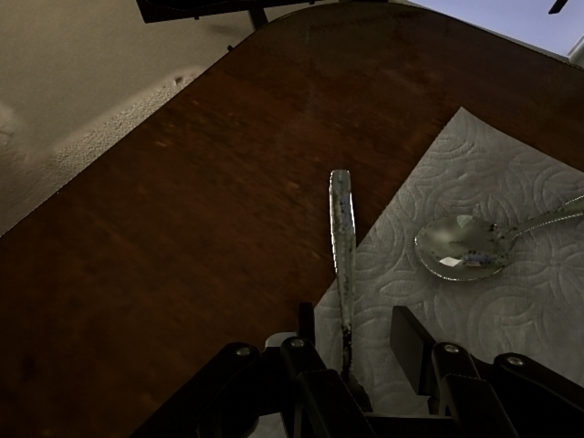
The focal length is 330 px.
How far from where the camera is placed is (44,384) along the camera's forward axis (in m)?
0.165

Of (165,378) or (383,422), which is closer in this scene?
(383,422)

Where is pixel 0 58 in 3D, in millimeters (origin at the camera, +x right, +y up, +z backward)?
(-1223, 672, -1401)

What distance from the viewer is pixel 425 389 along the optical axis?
0.414 ft

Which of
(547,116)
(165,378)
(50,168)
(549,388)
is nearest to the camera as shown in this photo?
(549,388)

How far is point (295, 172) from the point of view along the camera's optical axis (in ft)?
0.736

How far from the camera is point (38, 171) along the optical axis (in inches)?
45.45

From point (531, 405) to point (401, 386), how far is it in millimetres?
62

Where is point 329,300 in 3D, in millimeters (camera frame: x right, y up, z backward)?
(21, -45, -184)

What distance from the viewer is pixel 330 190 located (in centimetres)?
21.7

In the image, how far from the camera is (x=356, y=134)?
0.240m

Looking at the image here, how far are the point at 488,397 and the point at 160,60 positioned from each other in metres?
1.629

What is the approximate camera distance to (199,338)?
0.576 ft

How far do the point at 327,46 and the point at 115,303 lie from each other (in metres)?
0.251

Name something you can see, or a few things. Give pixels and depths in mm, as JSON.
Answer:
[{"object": "spoon", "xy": [483, 241], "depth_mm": 199}, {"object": "silver fork", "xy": [338, 228], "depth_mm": 196}]

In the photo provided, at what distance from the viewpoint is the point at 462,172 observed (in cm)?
22.4

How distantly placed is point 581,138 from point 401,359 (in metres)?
0.223

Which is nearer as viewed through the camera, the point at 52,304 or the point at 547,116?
the point at 52,304
